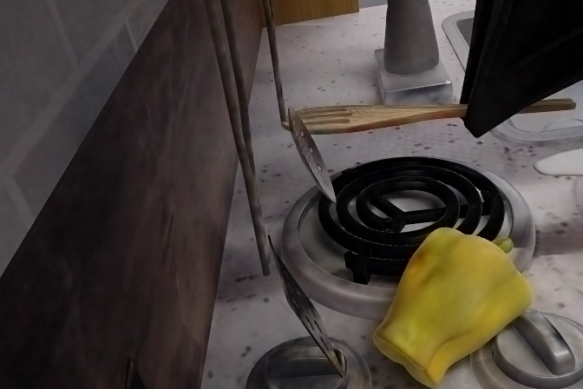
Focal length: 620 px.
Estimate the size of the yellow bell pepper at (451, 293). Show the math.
Physical size ≈ 7.3 cm
Opposite edges: (382, 353), (512, 242)
Size in pixels = √((512 - 382)² + (353 - 242)²) = 171 px
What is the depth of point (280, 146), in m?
0.445
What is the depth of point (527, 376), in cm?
23.8
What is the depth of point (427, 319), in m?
0.237
